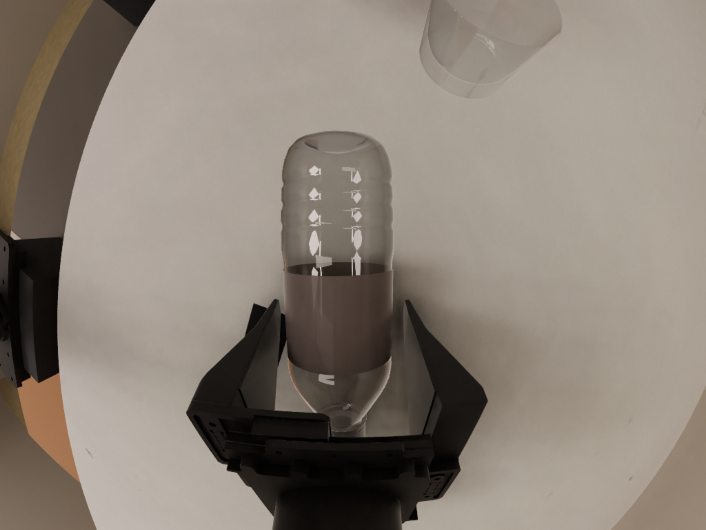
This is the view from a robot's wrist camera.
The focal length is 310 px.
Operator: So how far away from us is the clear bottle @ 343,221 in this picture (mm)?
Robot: 129 mm
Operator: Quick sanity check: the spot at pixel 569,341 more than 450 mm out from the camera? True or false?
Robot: false
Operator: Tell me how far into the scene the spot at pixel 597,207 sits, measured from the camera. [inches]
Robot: 7.0 in
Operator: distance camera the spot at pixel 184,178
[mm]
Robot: 187 mm
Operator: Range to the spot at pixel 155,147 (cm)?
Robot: 18.5 cm
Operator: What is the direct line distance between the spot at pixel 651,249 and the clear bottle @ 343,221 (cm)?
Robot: 27.4 cm
